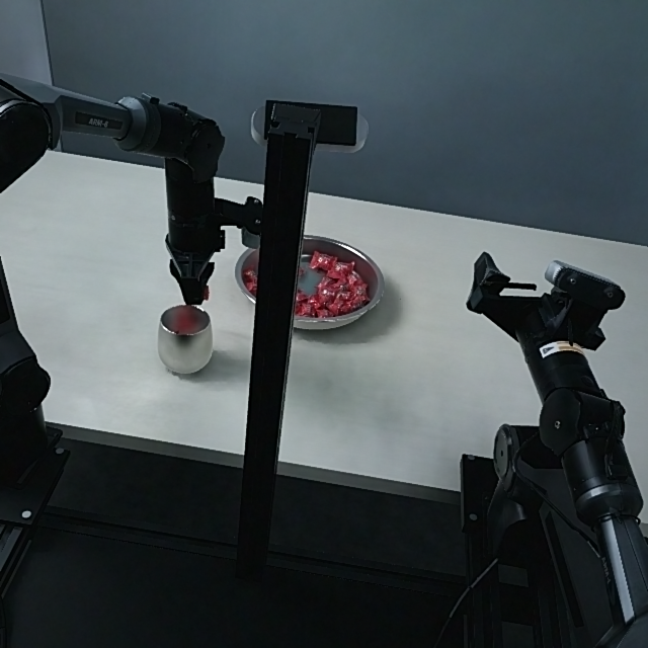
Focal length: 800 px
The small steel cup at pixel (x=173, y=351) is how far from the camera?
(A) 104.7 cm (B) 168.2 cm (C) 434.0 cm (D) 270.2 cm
(A)

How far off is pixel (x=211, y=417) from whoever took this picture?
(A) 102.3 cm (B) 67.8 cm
(A)

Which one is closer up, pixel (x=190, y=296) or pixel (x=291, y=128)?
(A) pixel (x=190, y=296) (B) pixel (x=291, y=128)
(B)

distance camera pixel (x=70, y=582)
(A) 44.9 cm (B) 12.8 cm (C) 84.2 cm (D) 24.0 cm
(C)

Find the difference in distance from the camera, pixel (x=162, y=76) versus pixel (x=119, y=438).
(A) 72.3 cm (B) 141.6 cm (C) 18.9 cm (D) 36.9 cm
(A)

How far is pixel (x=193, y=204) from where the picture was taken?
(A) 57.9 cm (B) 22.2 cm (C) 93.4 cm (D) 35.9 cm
(C)

